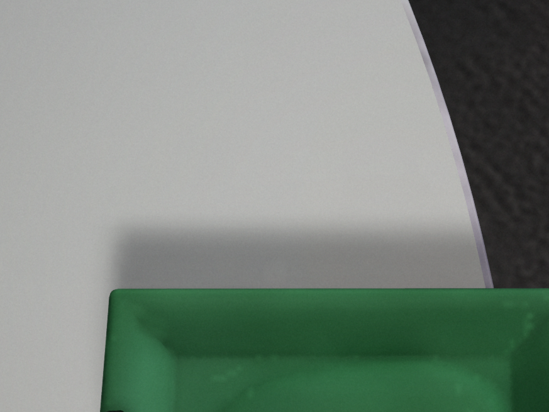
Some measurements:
Q1. closer to camera: the surface at <9, 368> or the surface at <526, 217>?
A1. the surface at <9, 368>

Q2. closer to camera: the surface at <512, 105> or the surface at <246, 163>?
A2. the surface at <246, 163>

Q3. closer to camera: the surface at <268, 295> or the surface at <44, 294>?
A3. the surface at <268, 295>

Q4. Looking at this photo, what's the depth of the surface at <324, 128>? (Unit: centimeters) Round it.
A4. approx. 26 cm

Q5. Taking depth into account, what's the distance between the surface at <324, 128> and the surface at <526, 217>? (Unit: centimeters) Round it.
A5. approx. 78 cm

Q6. The surface at <246, 163> and the surface at <268, 295>: distance? (Unit: centimeters) Round it.
A6. approx. 15 cm

